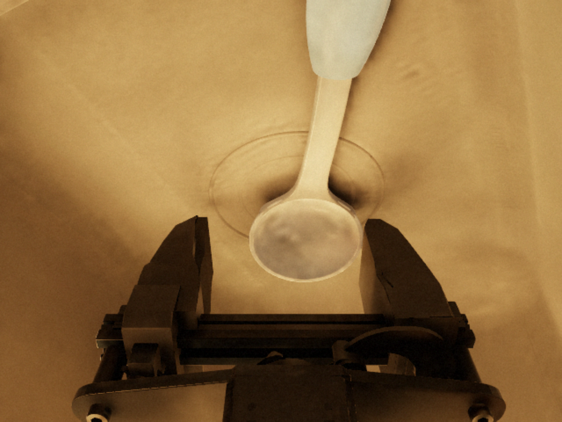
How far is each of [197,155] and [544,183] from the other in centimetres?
10.0

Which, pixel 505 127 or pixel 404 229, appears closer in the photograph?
pixel 505 127

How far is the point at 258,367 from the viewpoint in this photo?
0.386 feet

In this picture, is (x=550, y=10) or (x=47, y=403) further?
(x=47, y=403)

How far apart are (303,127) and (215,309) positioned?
116 millimetres

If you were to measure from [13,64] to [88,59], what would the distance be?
0.064 feet

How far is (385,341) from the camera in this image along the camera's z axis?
0.12 metres

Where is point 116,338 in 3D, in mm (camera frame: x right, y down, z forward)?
(-43, 33, 134)

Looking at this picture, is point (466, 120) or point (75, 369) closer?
point (466, 120)

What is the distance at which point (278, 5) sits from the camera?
12.1 centimetres

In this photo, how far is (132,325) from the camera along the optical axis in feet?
0.42

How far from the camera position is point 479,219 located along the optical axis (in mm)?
188

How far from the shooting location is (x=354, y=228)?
0.580ft

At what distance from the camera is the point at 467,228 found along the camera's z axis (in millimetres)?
192

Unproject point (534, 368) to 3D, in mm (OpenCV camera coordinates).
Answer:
(102, 64, 207)

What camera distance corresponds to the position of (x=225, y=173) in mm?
166

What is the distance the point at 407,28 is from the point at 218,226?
96 millimetres
